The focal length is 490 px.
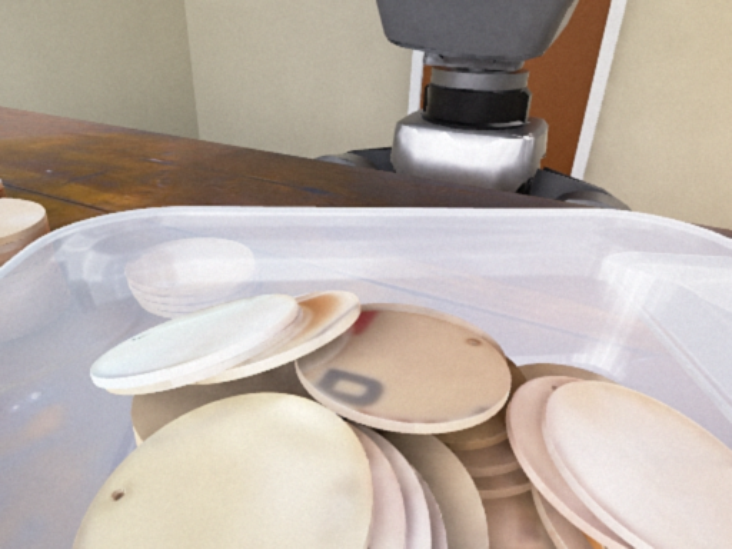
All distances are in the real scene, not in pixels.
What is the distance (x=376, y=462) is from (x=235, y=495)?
0.080 feet

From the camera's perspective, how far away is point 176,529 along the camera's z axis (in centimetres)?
7.7

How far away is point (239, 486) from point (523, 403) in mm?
66

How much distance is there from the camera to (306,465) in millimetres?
84

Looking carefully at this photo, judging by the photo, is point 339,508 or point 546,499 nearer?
point 339,508

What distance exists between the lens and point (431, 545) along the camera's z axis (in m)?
0.075

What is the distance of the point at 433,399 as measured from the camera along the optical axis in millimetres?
97

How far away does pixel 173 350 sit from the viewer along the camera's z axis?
0.104 m

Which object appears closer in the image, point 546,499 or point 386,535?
point 386,535

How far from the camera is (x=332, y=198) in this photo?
0.312 m

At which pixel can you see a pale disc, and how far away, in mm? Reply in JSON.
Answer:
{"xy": [192, 342], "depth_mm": 107}

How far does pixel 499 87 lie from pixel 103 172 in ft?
1.019

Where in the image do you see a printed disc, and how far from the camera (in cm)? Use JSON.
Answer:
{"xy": [438, 368], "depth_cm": 10.8}

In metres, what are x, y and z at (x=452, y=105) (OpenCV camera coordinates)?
(0.073, -0.143, 0.412)

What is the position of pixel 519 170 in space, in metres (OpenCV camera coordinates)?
(0.127, -0.086, 0.403)

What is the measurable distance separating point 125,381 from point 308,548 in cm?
4.9

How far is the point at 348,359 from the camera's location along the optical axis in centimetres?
10.8

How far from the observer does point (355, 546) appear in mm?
72

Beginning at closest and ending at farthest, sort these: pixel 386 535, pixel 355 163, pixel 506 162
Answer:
pixel 386 535 < pixel 506 162 < pixel 355 163
